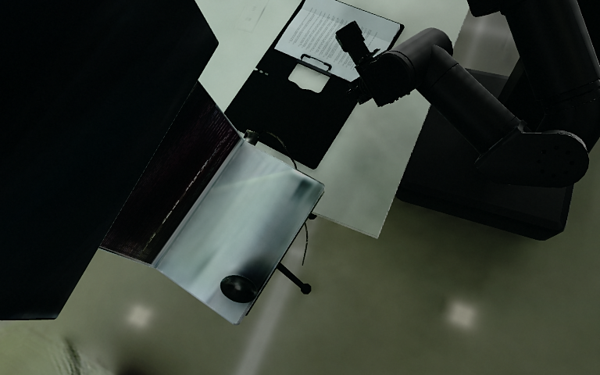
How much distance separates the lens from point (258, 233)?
2.946 feet

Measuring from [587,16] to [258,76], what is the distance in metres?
0.787

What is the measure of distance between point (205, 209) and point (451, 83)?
0.583m

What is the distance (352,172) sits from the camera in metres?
1.051

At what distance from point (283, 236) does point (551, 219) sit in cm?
103.1

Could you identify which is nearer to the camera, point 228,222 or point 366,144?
point 228,222

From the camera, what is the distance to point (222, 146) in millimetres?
912

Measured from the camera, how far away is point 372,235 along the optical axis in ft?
3.273

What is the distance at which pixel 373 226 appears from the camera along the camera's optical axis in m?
0.997

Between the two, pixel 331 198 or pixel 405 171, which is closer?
pixel 331 198

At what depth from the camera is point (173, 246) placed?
3.011ft

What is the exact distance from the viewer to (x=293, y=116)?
3.705 ft

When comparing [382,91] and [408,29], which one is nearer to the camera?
[382,91]

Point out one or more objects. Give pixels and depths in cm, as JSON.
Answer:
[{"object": "black clipboard folder", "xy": [303, 112], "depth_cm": 112.7}, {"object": "black mouse", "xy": [242, 294], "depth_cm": 83.0}]

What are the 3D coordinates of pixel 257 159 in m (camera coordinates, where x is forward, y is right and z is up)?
(0.956, -0.100, 0.065)

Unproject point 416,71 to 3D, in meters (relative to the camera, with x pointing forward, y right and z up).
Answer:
(0.630, 0.180, 0.179)

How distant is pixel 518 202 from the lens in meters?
1.436

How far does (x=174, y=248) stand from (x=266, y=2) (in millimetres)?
818
